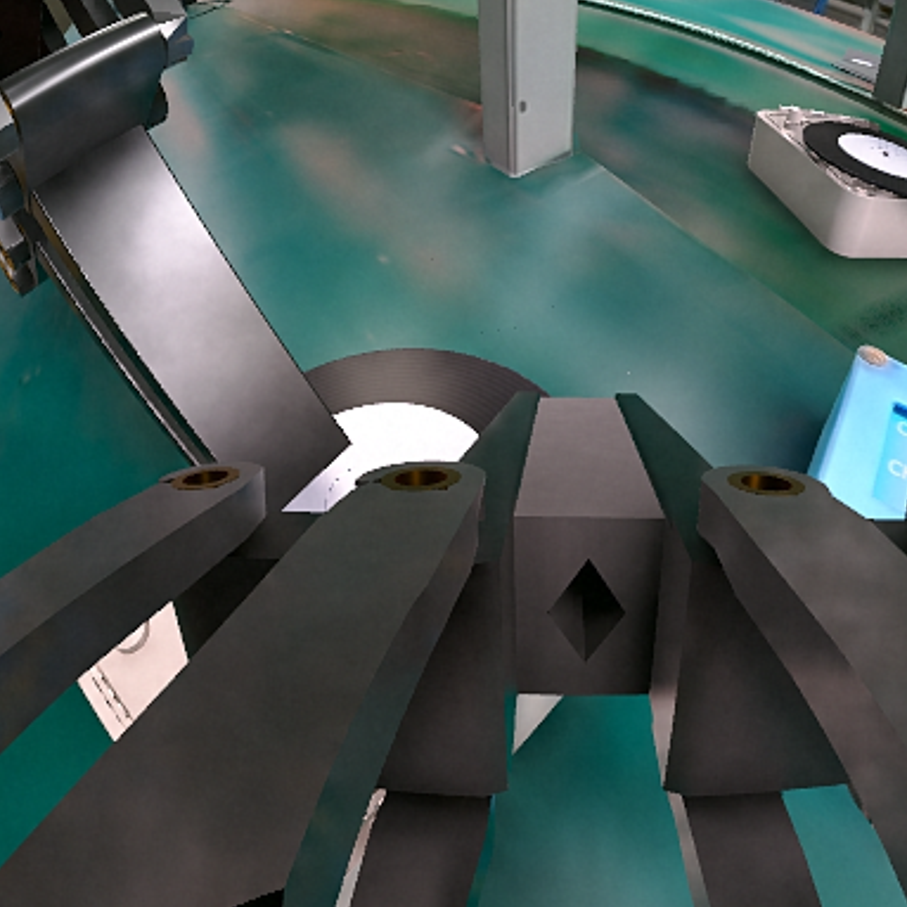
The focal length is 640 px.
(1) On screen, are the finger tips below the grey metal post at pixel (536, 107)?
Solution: yes
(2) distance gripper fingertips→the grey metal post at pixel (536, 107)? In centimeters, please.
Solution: 28.1cm
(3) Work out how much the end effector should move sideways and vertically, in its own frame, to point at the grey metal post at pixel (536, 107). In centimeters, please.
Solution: left: 1.8cm and up: 13.2cm
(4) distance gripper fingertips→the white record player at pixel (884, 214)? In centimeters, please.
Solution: 29.4cm
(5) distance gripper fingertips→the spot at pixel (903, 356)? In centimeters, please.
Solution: 23.7cm
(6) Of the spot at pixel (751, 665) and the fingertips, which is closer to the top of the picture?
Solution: the fingertips
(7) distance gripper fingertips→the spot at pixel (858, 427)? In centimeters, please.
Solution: 9.0cm
